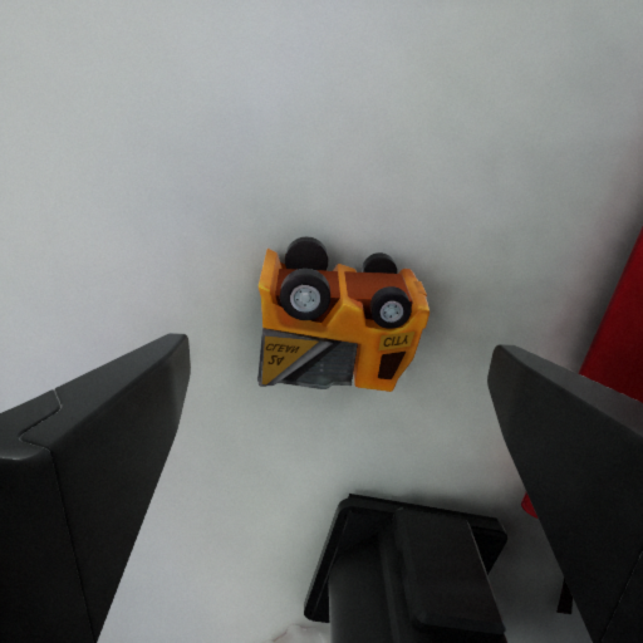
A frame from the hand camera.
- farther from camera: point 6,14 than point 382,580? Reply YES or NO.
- NO.
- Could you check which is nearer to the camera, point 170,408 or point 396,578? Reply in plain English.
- Going with point 170,408.
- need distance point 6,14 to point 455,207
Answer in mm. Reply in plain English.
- Around 122 mm.
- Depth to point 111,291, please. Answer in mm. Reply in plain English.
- 150 mm, roughly.
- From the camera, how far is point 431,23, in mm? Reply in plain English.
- That's 122 mm.
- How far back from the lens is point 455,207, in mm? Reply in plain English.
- Close to 141 mm.
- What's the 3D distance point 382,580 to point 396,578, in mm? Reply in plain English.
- That's roughly 9 mm.
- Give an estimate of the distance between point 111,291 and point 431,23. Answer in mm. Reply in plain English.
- Looks like 114 mm.
